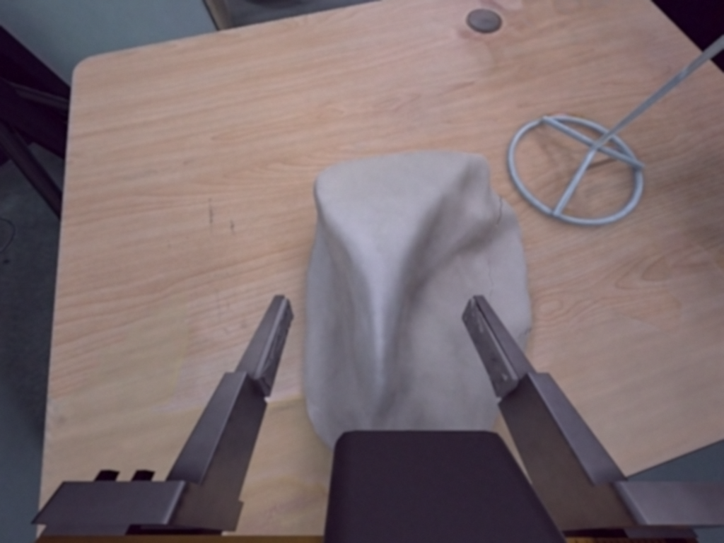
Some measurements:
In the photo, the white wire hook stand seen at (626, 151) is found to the right of the gripper.
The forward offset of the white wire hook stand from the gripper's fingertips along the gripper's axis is 20.0 centimeters.
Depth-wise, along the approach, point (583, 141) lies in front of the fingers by 18.6 centimeters.
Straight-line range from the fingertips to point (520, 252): 14.9 centimeters.
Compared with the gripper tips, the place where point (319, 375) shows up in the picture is lower.
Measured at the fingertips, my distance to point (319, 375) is 9.1 centimeters.
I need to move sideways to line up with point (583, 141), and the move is 21.8 centimeters right.
